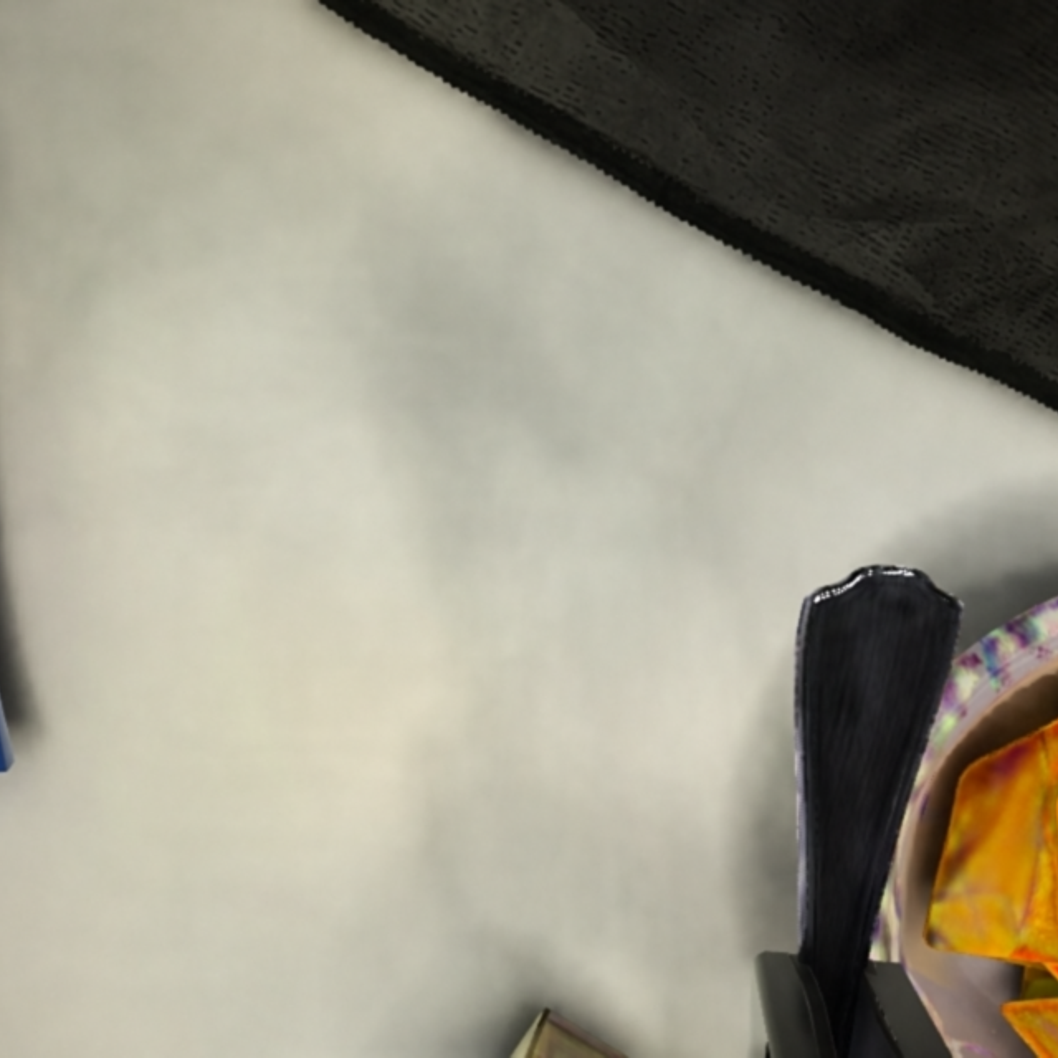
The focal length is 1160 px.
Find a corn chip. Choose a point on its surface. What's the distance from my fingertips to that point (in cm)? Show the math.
Where the fingertips would meet: pixel (821, 1024), depth: about 15.9 cm
Corn chip: pixel (984, 885), depth: about 25.7 cm
Ahead = object depth - fingertip depth = 25.7 - 15.9 = 9.8 cm
Right of the fingertips: about 5.0 cm
Down from the fingertips: about 1.1 cm
Total distance = sqrt(ahead^2 + right^2 + down^2) = sqrt(9.8^2 + 5.0^2 + 1.1^2) = 11.1 cm
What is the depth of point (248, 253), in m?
0.257
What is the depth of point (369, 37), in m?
0.252
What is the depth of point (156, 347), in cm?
25.9
